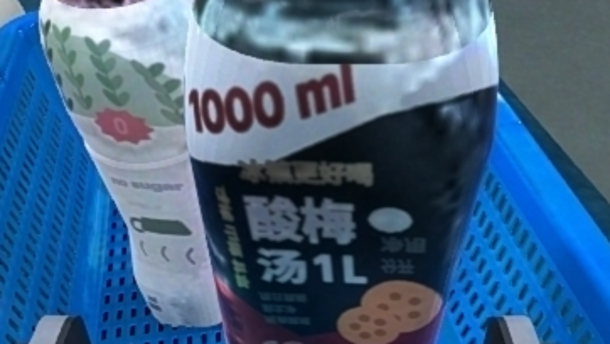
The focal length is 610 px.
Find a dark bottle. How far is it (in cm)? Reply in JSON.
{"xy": [395, 56], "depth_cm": 10.4}
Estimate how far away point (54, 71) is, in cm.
22.0
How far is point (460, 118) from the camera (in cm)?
11.3
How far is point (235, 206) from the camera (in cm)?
12.7
